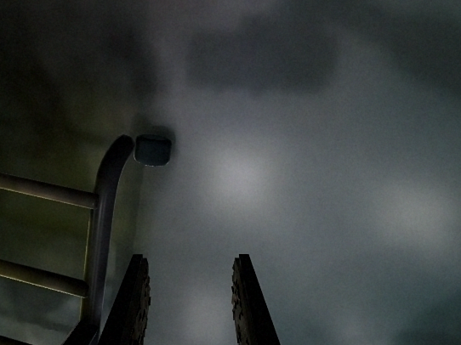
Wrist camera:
left shift needed to align gripper with point x=365, y=183? True or false?
false
How far should the end effector advance along its axis to be level with the metal clothes rack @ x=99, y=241? (Unit: inches)
6.4 in
Give the horizontal offset in the image from the fingertips to the metal clothes rack. (Unit: inches)
3.8 in to the left
Give me the side offset to point x=317, y=147, measured from the fingertips. (Unit: inches)
5.8 in to the right
What depth does the camera see point x=317, y=147 at? (Unit: inches)
15.1 in
